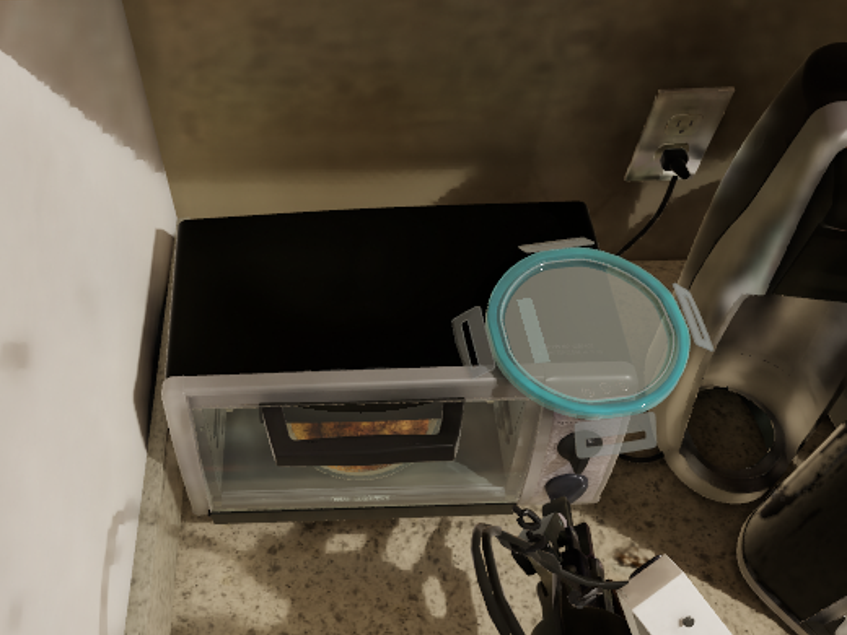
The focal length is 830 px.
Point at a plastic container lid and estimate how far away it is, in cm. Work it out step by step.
Location: (596, 355)
Endpoints: (501, 278), (666, 397)
Size in the image = √((666 - 501)² + (397 - 278)²) = 203 px
Physical size ≈ 16.2 cm
Depth = focal length · physical size / size in the image = 830 · 16.2 / 203 = 66.2 cm
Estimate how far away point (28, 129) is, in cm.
49.3
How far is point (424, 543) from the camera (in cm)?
81.8
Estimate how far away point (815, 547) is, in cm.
68.3
